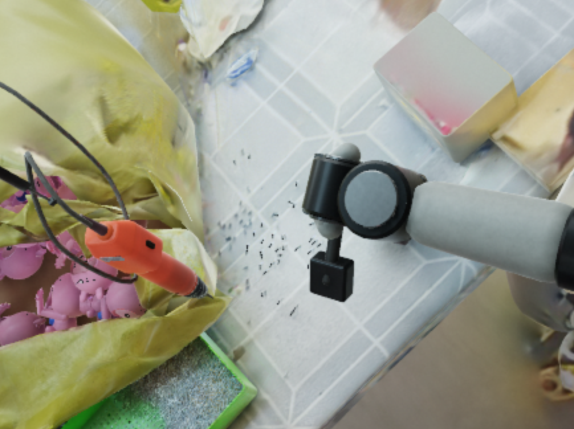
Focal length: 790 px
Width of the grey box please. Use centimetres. 15.0
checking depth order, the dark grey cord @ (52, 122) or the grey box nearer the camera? dark grey cord
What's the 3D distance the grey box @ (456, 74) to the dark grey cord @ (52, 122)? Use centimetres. 44.1
